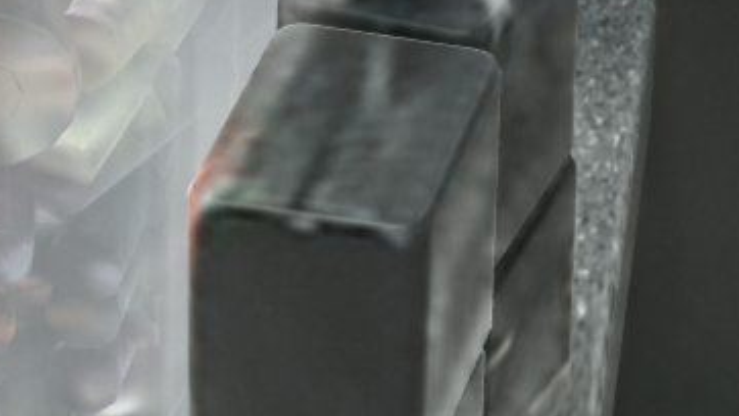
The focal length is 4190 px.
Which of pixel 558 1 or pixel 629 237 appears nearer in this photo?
pixel 558 1

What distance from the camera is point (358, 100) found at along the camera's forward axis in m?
0.730

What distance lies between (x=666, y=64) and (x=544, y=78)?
0.217m

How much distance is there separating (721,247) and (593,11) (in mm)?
82

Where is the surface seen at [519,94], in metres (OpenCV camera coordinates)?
(0.028, -0.021, 0.779)

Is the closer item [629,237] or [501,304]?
[501,304]

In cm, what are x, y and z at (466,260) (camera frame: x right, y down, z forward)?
(1.7, 0.9, 73.8)

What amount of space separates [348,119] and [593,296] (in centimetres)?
17.5

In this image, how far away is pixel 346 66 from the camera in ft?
2.425

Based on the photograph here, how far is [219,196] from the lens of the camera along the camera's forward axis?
0.706 m

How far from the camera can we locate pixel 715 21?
0.997 m

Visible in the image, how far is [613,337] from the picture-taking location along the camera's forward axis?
2.909ft

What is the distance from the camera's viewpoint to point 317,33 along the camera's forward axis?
29.45 inches

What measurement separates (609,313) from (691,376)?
0.574 ft

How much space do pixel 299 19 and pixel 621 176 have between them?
18.2 cm

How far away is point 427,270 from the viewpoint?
0.707 meters

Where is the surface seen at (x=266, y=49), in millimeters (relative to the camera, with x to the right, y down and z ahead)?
(-18, -28, 745)

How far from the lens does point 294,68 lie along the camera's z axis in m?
0.738

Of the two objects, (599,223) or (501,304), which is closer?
(501,304)

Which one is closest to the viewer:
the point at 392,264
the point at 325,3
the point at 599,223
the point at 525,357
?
the point at 392,264

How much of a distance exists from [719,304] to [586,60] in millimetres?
103

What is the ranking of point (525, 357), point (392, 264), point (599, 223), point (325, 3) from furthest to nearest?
point (599, 223) → point (525, 357) → point (325, 3) → point (392, 264)

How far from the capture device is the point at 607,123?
945 millimetres
